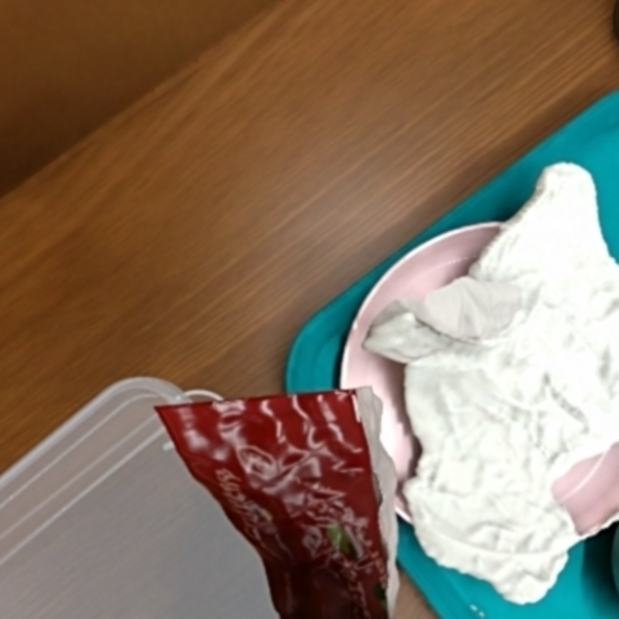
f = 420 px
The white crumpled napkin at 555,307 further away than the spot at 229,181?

Nope.

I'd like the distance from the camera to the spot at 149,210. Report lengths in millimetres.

276 mm.

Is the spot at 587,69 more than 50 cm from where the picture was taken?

Nope.

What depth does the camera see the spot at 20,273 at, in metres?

0.264 m.

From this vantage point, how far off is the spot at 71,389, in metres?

0.251 m.

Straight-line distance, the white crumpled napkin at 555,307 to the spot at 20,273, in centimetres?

31.3 cm.

